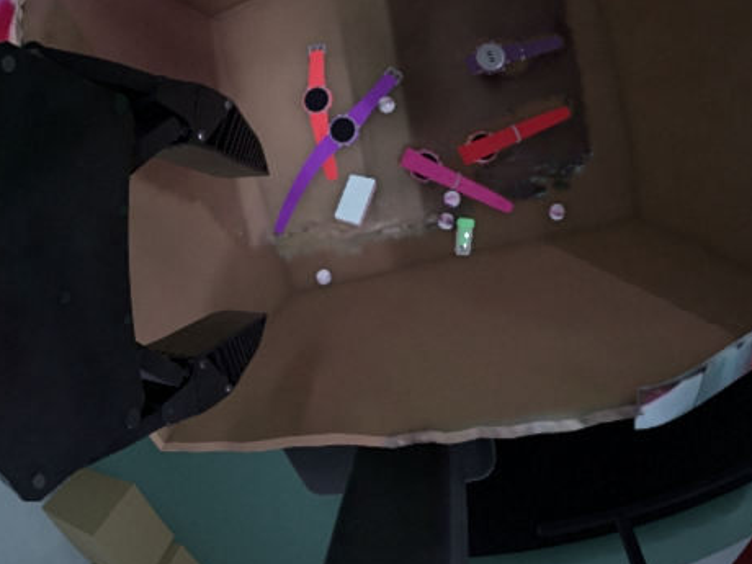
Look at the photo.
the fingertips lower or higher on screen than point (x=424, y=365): higher
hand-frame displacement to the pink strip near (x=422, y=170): right 7.1 cm, then up 7.3 cm, then forward 24.6 cm
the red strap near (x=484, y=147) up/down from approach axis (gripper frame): up 9.7 cm
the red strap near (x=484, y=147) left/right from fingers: right 14.0 cm
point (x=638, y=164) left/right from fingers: right 33.6 cm
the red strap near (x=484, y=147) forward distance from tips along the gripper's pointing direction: 23.7 cm
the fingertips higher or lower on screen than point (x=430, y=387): higher
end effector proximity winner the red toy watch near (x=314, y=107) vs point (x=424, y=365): point (x=424, y=365)
